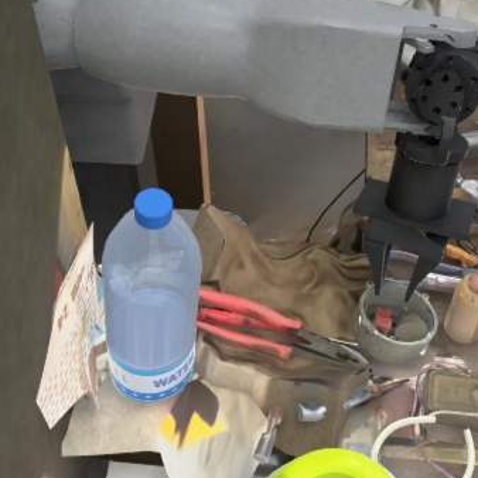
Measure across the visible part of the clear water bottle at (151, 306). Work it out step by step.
Real size ≈ 8.2 cm
Opposite edges: (103, 306), (197, 306)
Size in pixels = 197 - 103 = 94 px
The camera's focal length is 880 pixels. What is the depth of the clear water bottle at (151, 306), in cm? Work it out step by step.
Depth = focal length · real size / size in pixels = 880 · 8.2 / 94 = 76.8 cm
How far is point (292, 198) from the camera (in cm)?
204.5
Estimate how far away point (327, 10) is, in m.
0.71
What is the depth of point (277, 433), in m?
0.86
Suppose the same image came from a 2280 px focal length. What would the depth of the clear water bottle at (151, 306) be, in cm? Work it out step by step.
Depth = focal length · real size / size in pixels = 2280 · 8.2 / 94 = 198.9 cm
